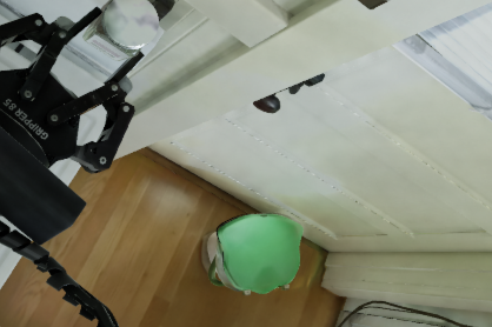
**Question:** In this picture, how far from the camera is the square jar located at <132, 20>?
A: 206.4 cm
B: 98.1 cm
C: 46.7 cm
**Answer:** C

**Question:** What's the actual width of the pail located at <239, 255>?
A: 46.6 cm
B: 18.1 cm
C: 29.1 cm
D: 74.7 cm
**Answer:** C

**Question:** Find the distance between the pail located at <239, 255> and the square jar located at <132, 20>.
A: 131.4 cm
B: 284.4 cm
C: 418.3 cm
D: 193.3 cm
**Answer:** A

